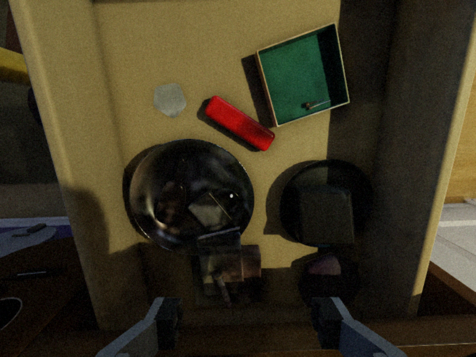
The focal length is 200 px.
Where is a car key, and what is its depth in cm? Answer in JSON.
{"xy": [176, 194], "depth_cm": 21.7}
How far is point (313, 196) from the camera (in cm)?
20.9
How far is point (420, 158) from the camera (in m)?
0.17
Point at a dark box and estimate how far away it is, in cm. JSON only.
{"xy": [330, 224], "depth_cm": 20.5}
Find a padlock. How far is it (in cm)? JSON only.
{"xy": [206, 210], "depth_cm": 22.6}
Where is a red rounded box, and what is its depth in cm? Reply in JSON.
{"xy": [256, 135], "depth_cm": 20.3}
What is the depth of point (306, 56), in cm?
19.6
